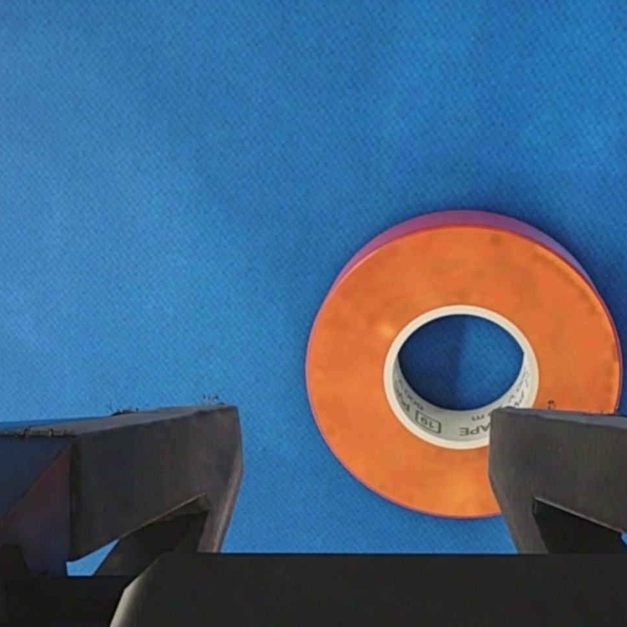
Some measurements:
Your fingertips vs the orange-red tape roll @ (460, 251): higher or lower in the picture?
lower
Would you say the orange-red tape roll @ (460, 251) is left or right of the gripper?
right
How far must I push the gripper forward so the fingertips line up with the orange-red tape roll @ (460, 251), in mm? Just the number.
53
